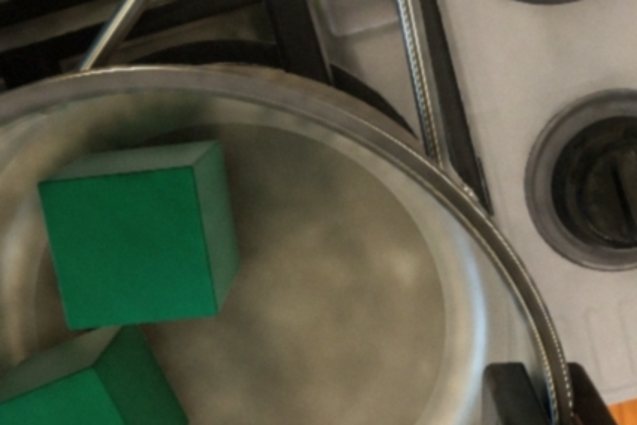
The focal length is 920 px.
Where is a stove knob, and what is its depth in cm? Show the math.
Pixel: (619, 209)
Opposite edges: (619, 116), (619, 252)
Size in pixels = 252 − 116 = 136 px
Actual size ≈ 3.6 cm
Depth = focal length × actual size / size in pixels = 920 × 3.6 / 136 = 24.4 cm
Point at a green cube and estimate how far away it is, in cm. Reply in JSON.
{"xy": [167, 254], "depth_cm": 17.1}
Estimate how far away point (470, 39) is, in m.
0.242
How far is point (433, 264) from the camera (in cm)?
20.4
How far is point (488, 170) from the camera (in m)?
0.250
